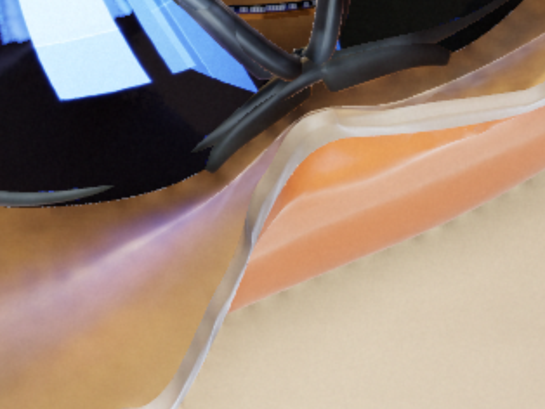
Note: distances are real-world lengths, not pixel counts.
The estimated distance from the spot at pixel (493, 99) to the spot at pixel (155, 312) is 2.0 inches.
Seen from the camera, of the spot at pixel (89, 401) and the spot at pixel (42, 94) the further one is the spot at pixel (42, 94).
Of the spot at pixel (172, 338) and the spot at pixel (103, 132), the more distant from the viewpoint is the spot at pixel (103, 132).
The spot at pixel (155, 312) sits 18.0 inches from the camera.
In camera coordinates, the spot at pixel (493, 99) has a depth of 18.1 inches.
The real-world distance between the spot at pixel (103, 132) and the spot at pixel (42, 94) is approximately 0.4 inches.
